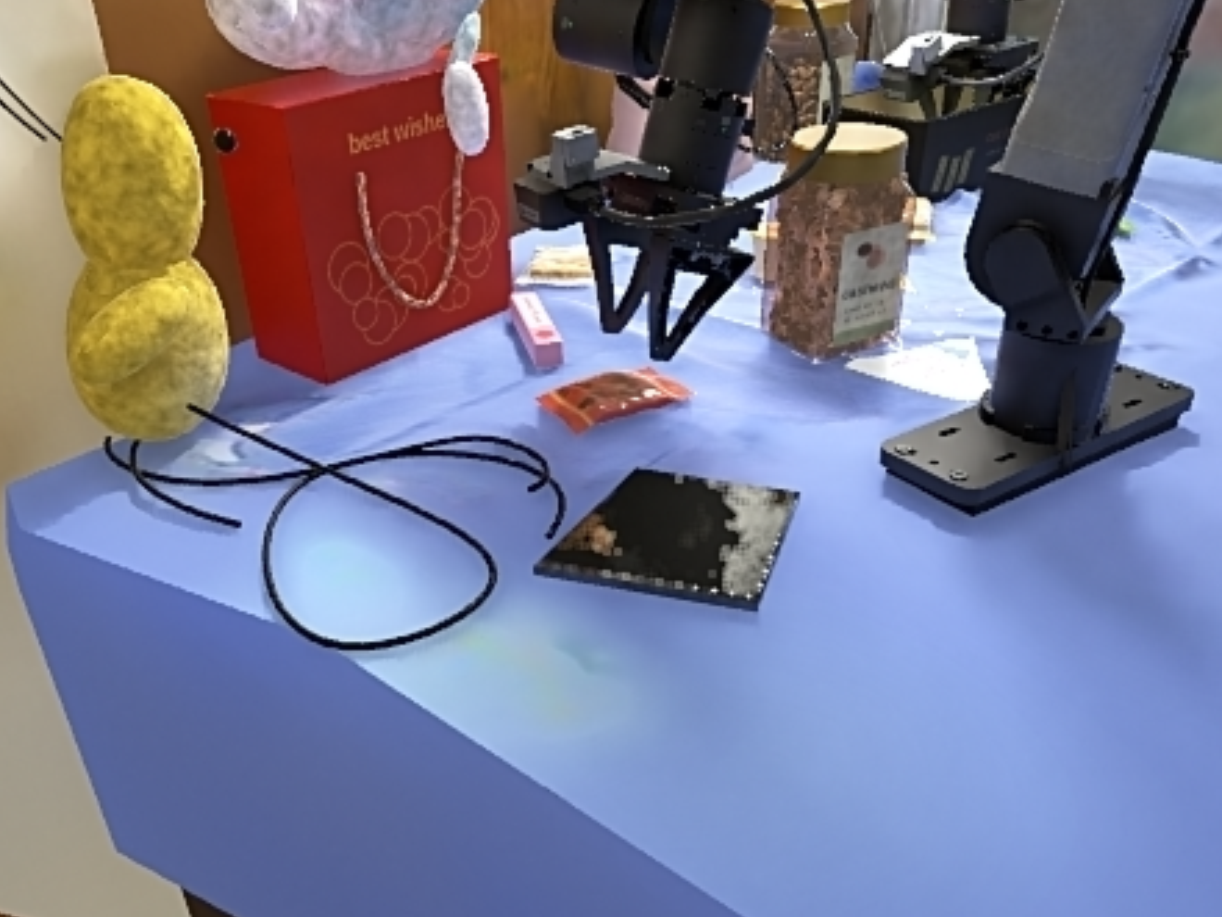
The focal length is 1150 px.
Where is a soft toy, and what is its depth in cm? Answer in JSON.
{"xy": [129, 223], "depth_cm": 67.6}
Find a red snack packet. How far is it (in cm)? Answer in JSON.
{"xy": [615, 401], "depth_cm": 75.2}
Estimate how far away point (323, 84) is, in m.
0.771
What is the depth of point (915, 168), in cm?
105.7
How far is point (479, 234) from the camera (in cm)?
87.3
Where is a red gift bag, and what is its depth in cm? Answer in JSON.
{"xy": [293, 290], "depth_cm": 79.8}
